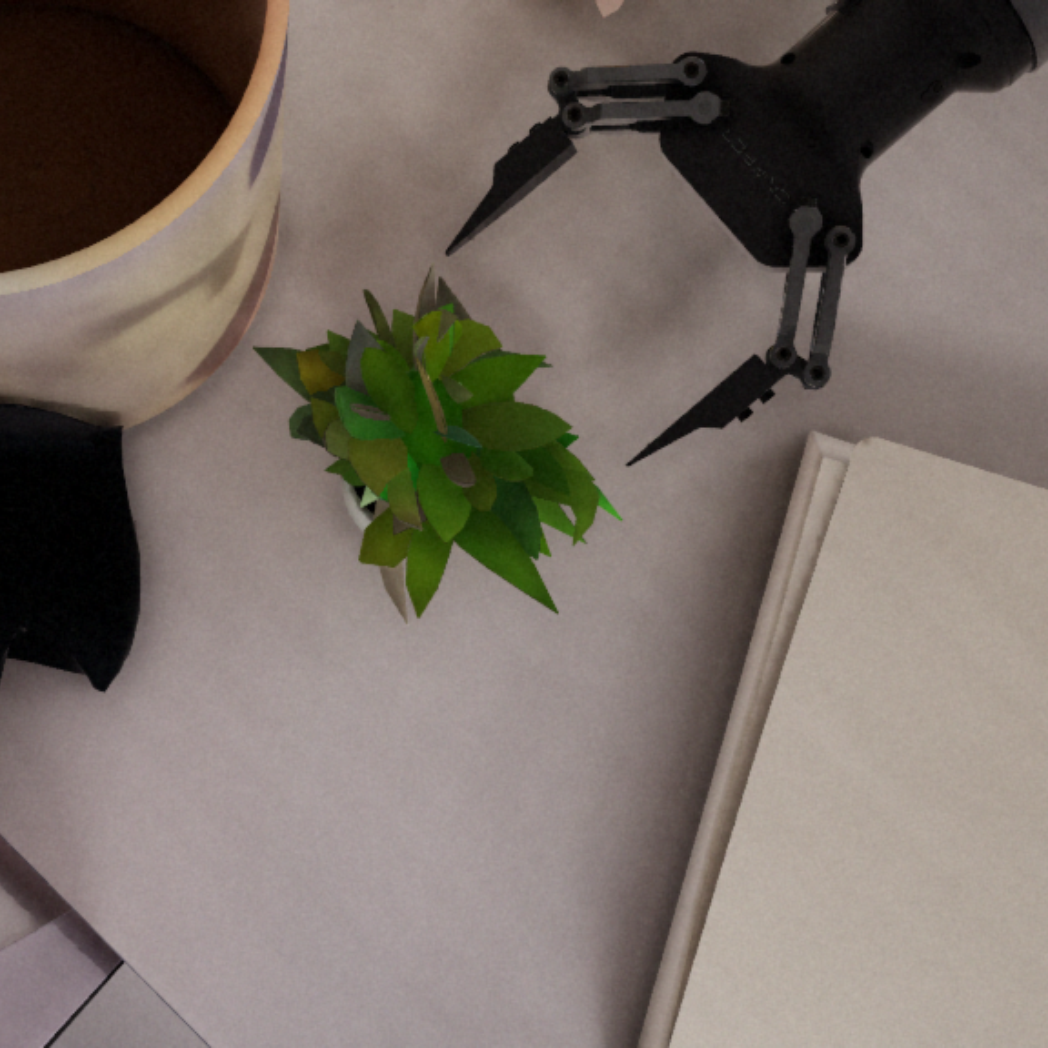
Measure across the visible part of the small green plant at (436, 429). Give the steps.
True size ≈ 11.1 cm
Opposite edges: (364, 289), (518, 589)
Size in pixels = √((518 − 364)² + (589 − 289)²) = 337 px
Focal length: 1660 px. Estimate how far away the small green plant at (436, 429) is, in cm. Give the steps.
Depth = focal length × true size / size in pixels = 1660 × 11.1 / 337 = 54.7 cm
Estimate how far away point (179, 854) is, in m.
0.60
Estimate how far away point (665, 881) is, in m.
0.61
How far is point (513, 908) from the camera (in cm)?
60.7
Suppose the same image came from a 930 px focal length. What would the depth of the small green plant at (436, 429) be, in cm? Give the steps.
Depth = focal length × true size / size in pixels = 930 × 11.1 / 337 = 30.6 cm
